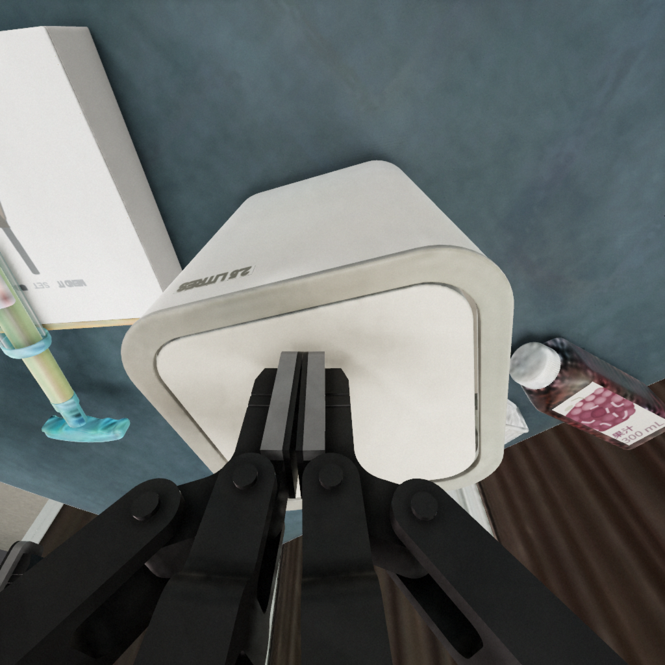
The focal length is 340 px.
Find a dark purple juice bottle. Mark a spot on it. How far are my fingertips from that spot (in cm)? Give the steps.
Where the fingertips would meet: pixel (303, 387), depth: about 10.7 cm
Dark purple juice bottle: pixel (624, 408), depth: about 29.3 cm
Ahead = object depth - fingertip depth = 29.3 - 10.7 = 18.6 cm
Right of the fingertips: about 26.3 cm
Down from the fingertips: about 4.9 cm
Distance = sqrt(ahead^2 + right^2 + down^2) = sqrt(18.6^2 + 26.3^2 + 4.9^2) = 32.6 cm
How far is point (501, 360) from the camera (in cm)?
12.0
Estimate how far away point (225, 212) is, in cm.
24.8
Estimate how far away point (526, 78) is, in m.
0.200
